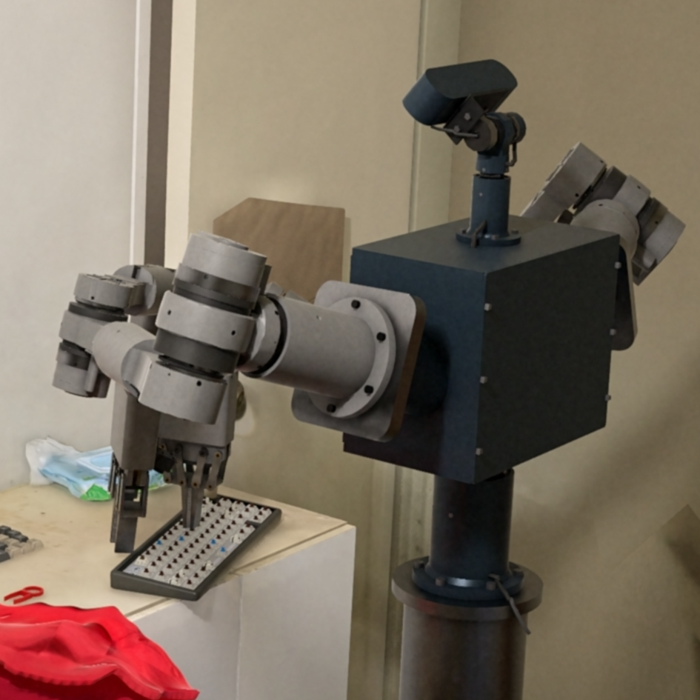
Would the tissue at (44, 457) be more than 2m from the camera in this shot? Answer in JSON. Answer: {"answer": true}
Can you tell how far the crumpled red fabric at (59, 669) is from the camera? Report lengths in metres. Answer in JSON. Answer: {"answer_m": 2.09}
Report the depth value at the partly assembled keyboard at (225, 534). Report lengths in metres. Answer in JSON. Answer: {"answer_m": 2.85}
